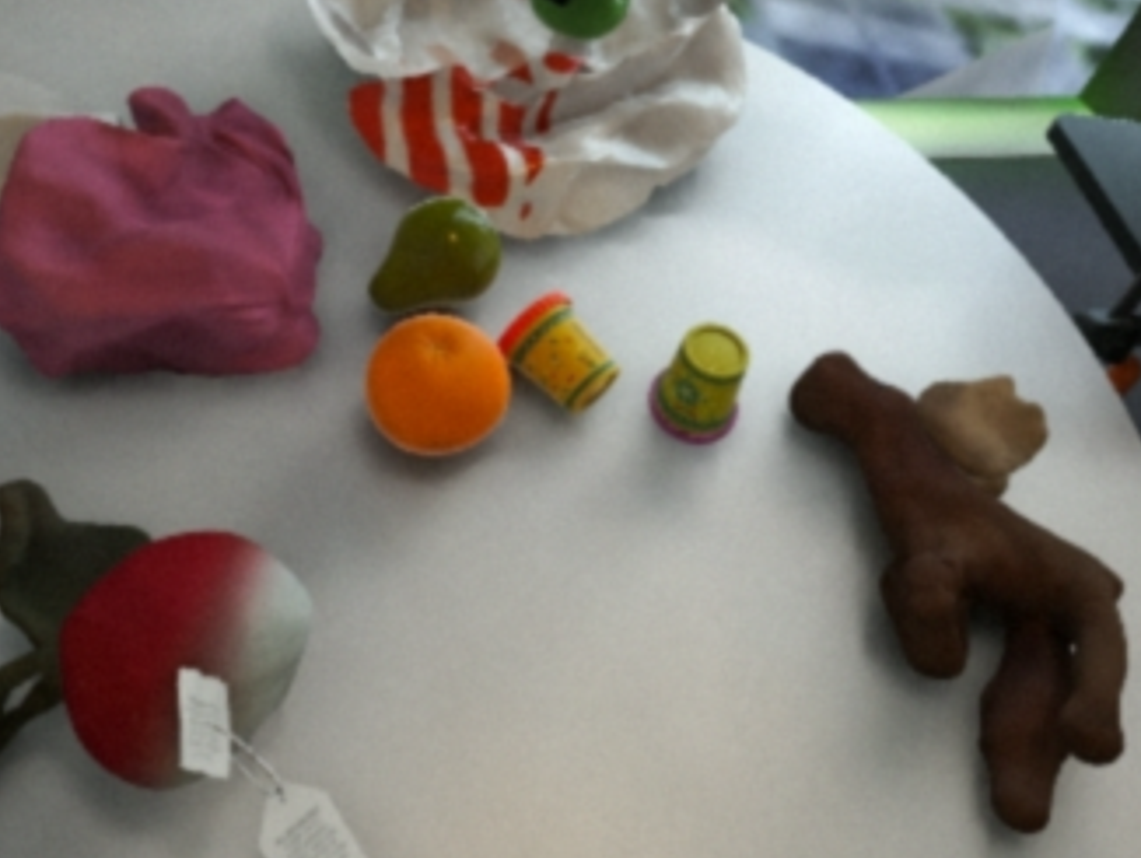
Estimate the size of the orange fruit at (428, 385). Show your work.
Real size: about 7.2 cm
Endpoints: (364, 385), (511, 385)
Apparent size = 511 - 364 = 147 px
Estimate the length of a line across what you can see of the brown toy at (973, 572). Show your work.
Real size: about 8.6 cm
Endpoints: (888, 612), (1053, 535)
Apparent size = sqrt((1053 - 888)^2 + (612 - 535)^2) = 182 px
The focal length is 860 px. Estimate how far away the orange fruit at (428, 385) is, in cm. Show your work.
Distance from the camera = focal length * real size / apparent size = 860 * 7.2 / 147 = 42.1 cm
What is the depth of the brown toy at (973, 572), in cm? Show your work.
Distance from the camera = focal length * real size / apparent size = 860 * 8.6 / 182 = 40.6 cm
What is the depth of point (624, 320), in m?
0.537
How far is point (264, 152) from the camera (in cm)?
53.1
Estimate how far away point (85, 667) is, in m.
0.277
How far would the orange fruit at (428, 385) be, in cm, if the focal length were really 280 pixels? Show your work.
Distance from the camera = focal length * real size / apparent size = 280 * 7.2 / 147 = 13.7 cm
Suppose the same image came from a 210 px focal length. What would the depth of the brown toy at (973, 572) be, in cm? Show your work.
Distance from the camera = focal length * real size / apparent size = 210 * 8.6 / 182 = 9.9 cm
